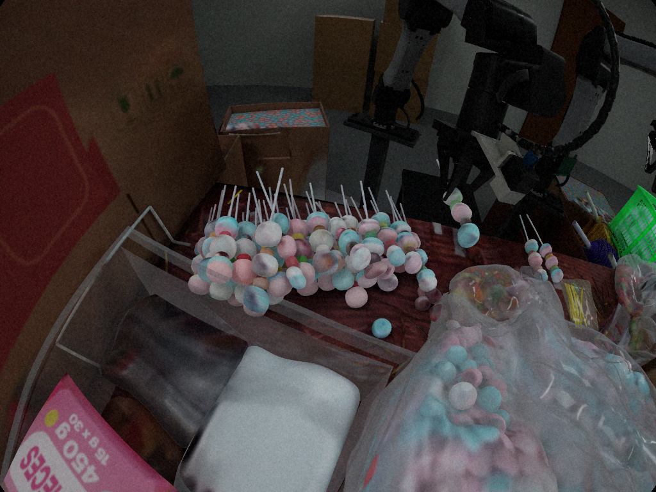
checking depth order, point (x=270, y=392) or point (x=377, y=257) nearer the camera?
Point (x=270, y=392)
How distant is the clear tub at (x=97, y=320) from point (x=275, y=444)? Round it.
About 10 inches
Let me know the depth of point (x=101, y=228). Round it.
About 11 inches
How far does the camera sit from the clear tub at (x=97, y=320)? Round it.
About 10 inches
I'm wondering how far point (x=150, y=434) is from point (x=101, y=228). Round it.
About 10 inches
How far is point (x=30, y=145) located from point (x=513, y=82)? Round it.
About 19 inches
